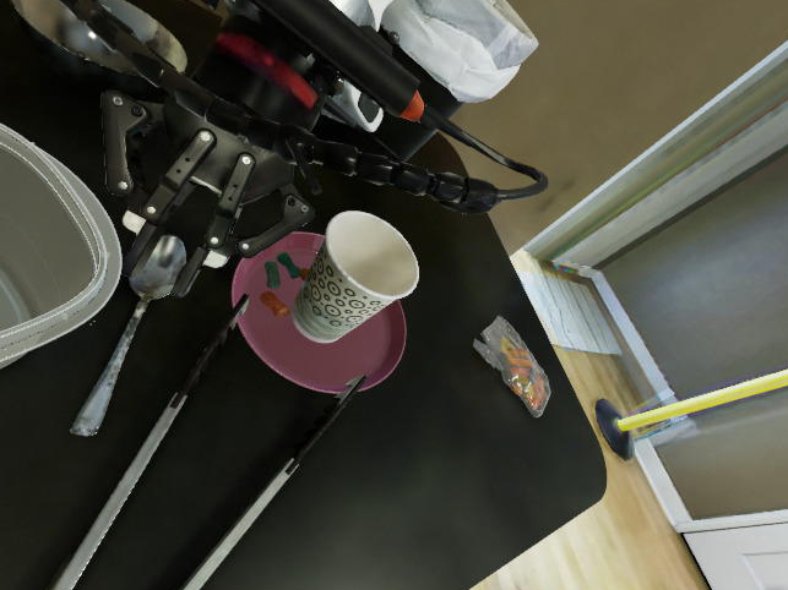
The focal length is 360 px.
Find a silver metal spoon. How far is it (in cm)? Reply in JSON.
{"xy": [168, 260], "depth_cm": 30.8}
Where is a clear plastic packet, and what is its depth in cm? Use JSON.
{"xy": [522, 372], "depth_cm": 51.1}
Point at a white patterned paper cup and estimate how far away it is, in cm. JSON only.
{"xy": [341, 287], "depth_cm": 28.2}
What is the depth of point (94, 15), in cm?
13.6
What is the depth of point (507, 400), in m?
0.493
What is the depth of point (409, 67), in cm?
44.2
